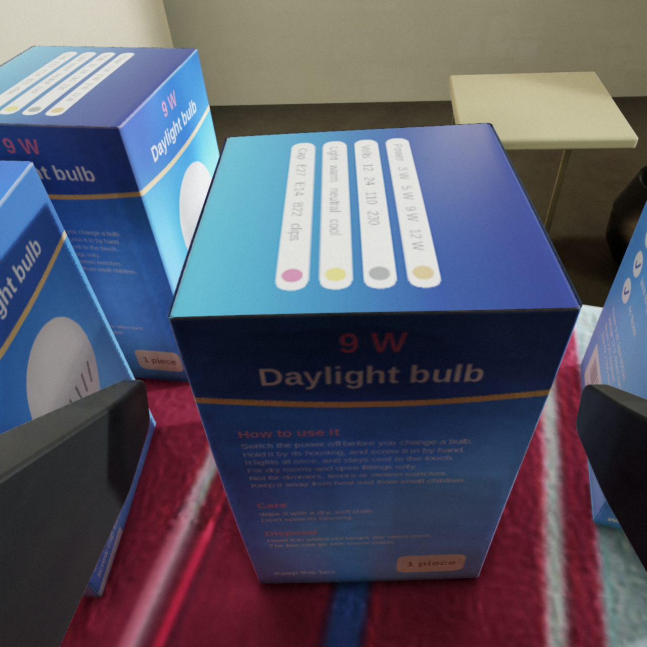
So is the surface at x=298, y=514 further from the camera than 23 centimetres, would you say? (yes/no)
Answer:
no
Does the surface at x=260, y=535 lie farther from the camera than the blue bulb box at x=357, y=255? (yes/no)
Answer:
yes
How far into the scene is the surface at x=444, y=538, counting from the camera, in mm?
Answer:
148 millimetres
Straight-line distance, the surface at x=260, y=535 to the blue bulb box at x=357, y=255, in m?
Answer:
0.087 metres
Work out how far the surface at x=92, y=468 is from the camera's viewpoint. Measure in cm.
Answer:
8.7 centimetres
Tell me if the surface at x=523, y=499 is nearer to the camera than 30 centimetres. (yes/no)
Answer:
yes
